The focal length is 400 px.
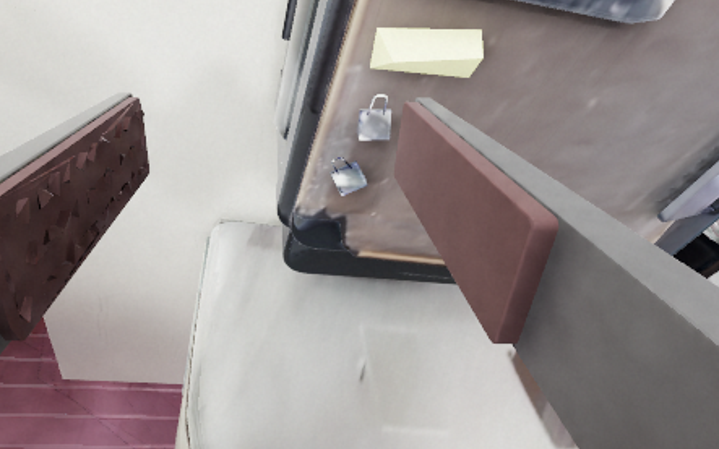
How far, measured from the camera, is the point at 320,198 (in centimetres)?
23.6

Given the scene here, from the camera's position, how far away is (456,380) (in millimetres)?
426

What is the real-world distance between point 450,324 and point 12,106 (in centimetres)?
48.6

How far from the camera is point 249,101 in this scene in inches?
13.75

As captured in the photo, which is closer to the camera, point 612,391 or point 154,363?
point 612,391

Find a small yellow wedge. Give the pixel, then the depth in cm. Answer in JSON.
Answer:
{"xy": [434, 59], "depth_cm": 17.1}

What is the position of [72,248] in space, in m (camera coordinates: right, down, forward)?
(-0.045, 0.004, 0.056)

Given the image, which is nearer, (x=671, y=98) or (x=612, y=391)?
(x=612, y=391)

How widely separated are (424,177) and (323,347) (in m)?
0.336

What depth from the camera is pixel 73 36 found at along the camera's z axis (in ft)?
0.889

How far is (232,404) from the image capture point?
0.324 m

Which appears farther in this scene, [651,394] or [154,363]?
[154,363]

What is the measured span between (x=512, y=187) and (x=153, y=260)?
0.522 metres

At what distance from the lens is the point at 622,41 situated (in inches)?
7.80

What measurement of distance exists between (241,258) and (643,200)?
336 mm

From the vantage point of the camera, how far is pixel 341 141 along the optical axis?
0.208 meters

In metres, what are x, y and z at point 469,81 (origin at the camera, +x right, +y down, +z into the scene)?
(0.049, -0.070, 0.197)

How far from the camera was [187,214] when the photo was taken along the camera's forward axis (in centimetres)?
43.9

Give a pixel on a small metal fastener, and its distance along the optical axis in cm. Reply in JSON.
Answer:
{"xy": [369, 124], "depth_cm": 19.8}
